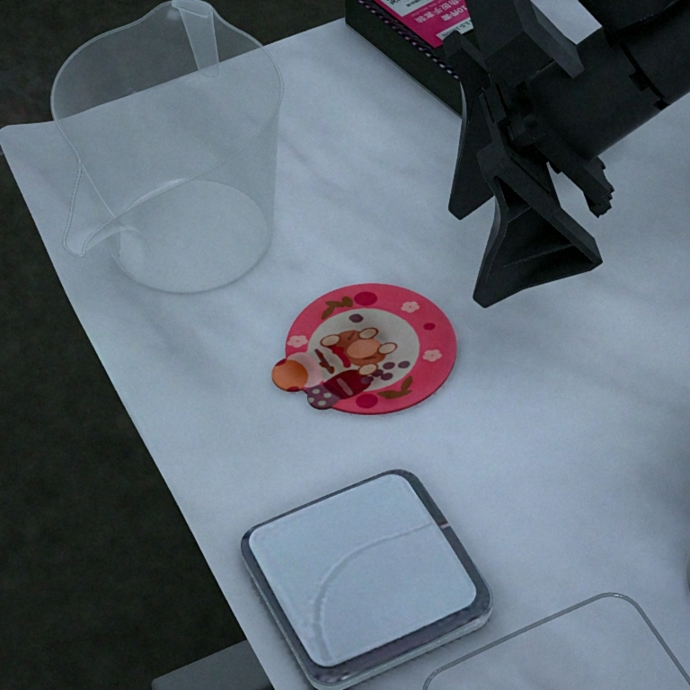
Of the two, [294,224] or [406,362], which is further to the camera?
[294,224]

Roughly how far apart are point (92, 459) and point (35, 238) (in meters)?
0.37

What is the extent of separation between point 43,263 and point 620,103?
135.6 centimetres

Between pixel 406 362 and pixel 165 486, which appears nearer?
pixel 406 362

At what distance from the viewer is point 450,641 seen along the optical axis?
0.98 m

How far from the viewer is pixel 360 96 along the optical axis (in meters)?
1.28

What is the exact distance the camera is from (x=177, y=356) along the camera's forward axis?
1.12 m

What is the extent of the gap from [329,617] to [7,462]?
1061mm

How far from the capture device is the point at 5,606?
1832 millimetres

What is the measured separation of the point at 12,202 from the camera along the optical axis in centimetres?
221.9

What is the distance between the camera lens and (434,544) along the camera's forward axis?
99.4 centimetres

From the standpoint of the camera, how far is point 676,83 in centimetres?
89.5

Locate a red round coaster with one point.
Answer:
(351,349)

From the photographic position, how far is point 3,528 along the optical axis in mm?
1896

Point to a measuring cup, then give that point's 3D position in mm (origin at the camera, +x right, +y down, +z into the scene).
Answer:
[141,166], at (-145, -128, 1207)

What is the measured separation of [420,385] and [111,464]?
0.91 m

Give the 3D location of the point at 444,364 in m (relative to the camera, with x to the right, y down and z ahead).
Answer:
(0.065, 0.013, 1.110)

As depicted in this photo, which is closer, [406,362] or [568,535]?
[568,535]

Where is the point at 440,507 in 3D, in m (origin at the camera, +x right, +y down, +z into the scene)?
(0.059, 0.100, 1.043)
